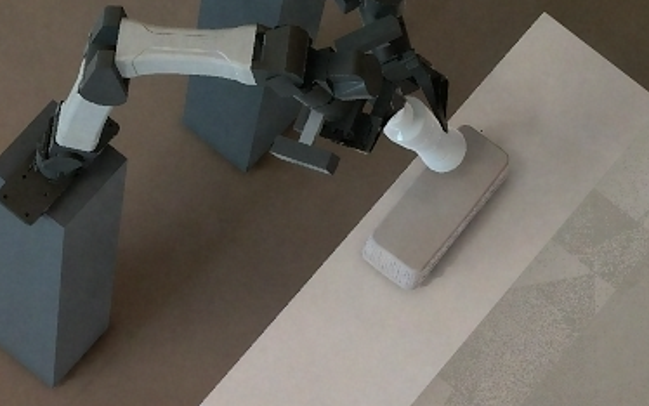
**Which object, the surface at (x=183, y=85) or the surface at (x=431, y=80), has more distance to the camera?**
The surface at (x=183, y=85).

**Which object, the surface at (x=242, y=151) or the surface at (x=398, y=377), has more distance to the camera?**
The surface at (x=242, y=151).

**Estimate the distance between the camera and the grey plastic basket at (x=415, y=243). Measure in m.**
About 4.45m.

**Checking: how far is the white bottle at (x=453, y=144) from my camera right now, in m?**
About 4.43m.

**What depth does the camera see the surface at (x=544, y=42) at, in m?**
About 4.65m.

**What's the camera depth reading for the surface at (x=103, y=106), in m?**
About 4.23m.

**Let me know the depth of the surface at (x=65, y=243). Measure in m.**
About 4.54m.

